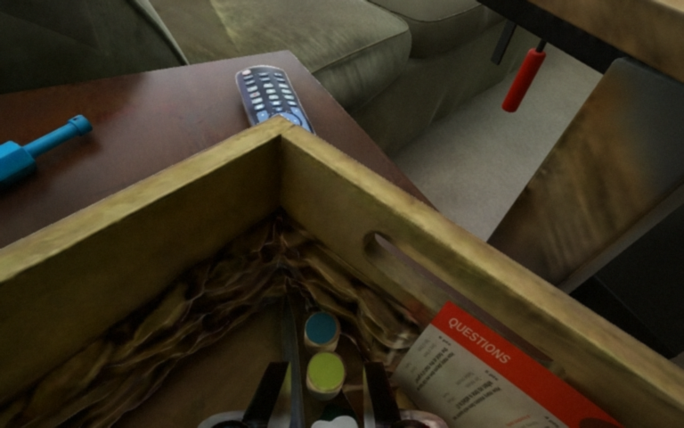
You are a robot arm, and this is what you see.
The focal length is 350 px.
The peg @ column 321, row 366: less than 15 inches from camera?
Yes
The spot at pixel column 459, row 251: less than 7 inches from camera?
Yes
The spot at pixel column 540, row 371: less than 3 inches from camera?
No
